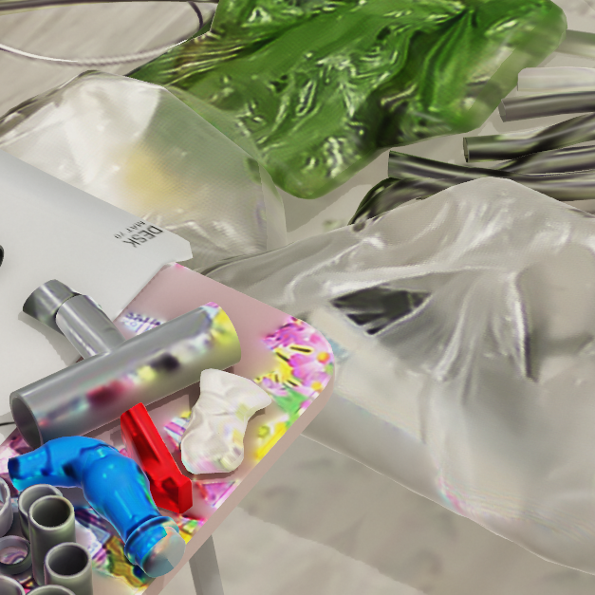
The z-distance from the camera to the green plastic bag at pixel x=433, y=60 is 2.61 m.
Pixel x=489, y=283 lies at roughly 2.42 m from the camera.
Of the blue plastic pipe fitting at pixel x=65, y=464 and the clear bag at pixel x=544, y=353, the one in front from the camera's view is the blue plastic pipe fitting.
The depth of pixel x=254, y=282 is 2.40 m.
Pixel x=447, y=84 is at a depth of 2.60 m.
